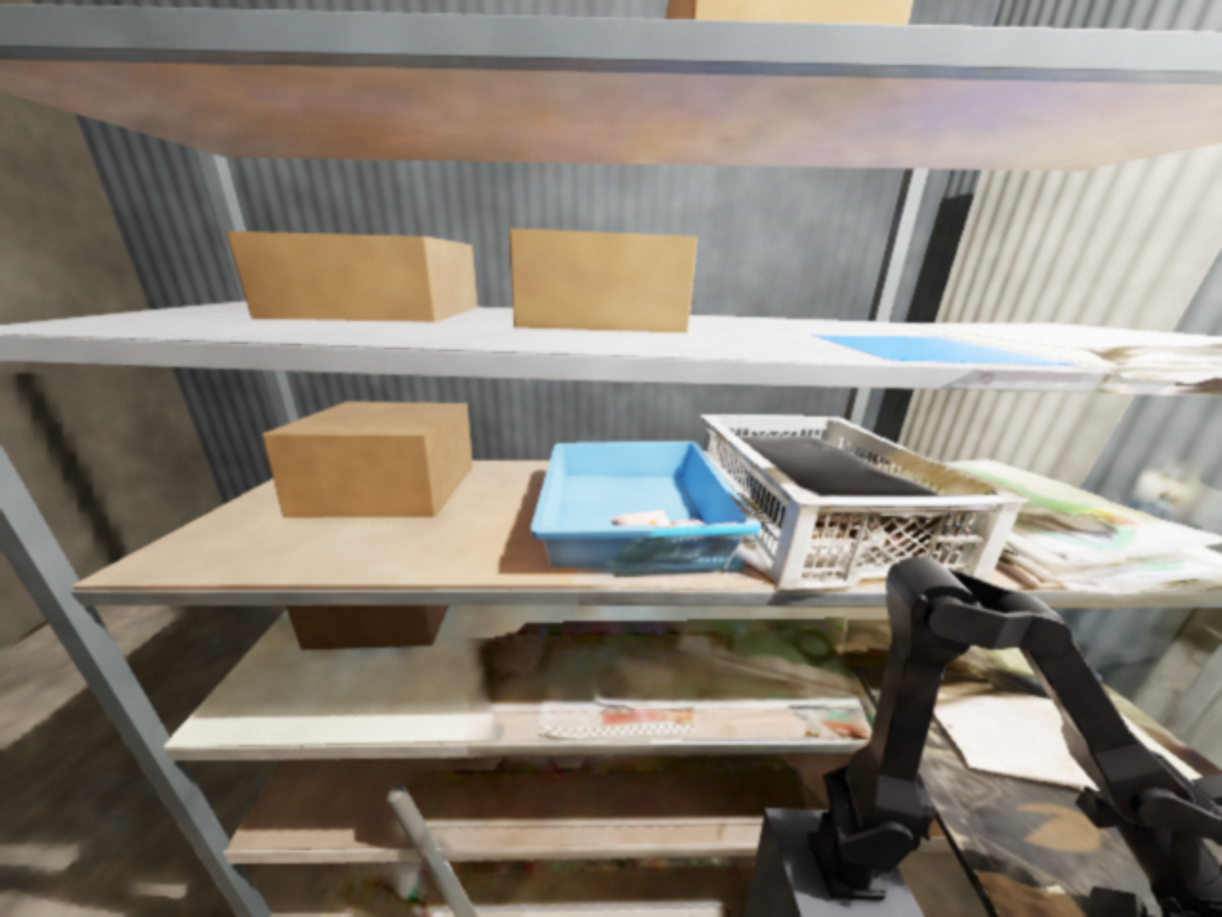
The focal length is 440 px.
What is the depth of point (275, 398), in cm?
104.1
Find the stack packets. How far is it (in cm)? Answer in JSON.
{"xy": [1091, 585], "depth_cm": 61.6}
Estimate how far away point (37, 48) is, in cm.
40.2
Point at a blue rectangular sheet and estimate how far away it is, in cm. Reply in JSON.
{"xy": [938, 356], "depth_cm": 56.8}
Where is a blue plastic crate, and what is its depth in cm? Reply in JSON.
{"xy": [669, 467], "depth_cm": 102.5}
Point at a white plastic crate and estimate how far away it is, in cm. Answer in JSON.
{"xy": [991, 541], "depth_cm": 64.1}
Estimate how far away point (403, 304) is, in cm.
67.3
